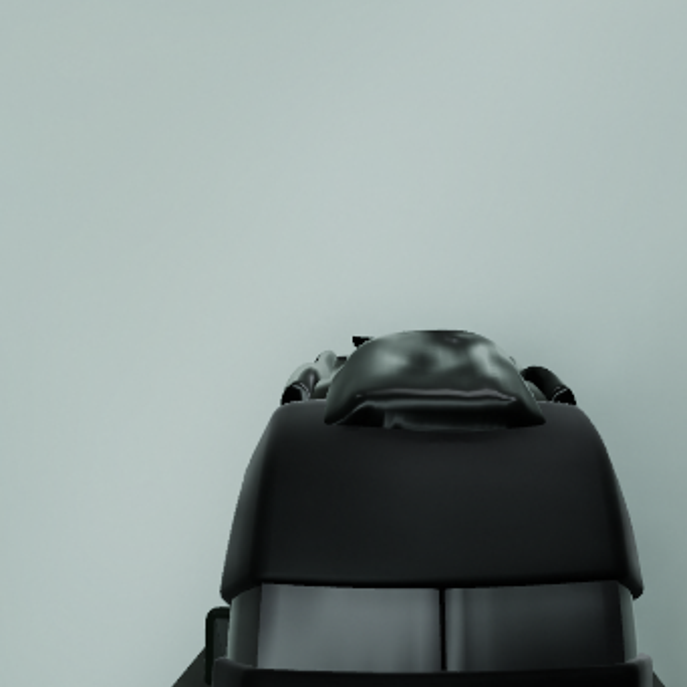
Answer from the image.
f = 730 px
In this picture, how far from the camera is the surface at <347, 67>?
I'd estimate 16.9 centimeters.
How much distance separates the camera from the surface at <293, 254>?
15.8 centimeters or so.
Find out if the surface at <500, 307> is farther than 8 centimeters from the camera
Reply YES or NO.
YES
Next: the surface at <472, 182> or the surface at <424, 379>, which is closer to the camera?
the surface at <424, 379>
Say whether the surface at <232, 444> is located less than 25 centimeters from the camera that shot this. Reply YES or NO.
YES
